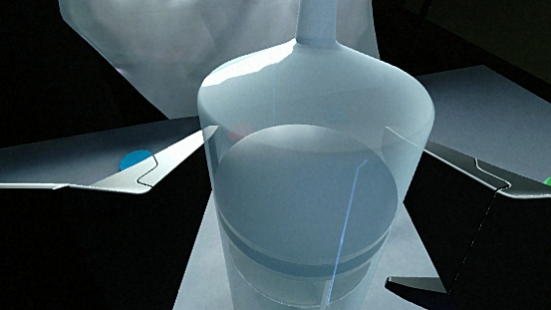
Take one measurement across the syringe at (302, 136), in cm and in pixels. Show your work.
Real size ≈ 5.7 cm
Edge pixels: (205, 153), (434, 114)
Size in pixels = sqrt((434 - 205)^2 + (153 - 114)^2) = 232 px
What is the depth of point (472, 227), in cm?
6.6
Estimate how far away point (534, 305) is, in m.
0.05
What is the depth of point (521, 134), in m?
0.54
